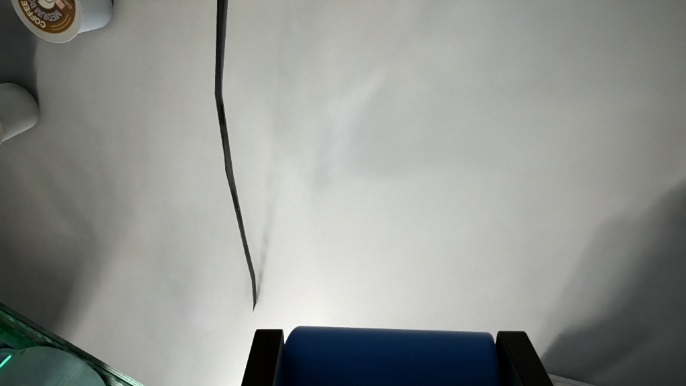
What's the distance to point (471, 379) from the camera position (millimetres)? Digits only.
109
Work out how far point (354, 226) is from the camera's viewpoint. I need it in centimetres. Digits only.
36.4
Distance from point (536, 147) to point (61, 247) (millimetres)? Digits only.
422
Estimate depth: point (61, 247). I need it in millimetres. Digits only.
415
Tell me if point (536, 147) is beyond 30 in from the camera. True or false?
False
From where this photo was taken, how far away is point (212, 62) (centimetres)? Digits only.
32.3
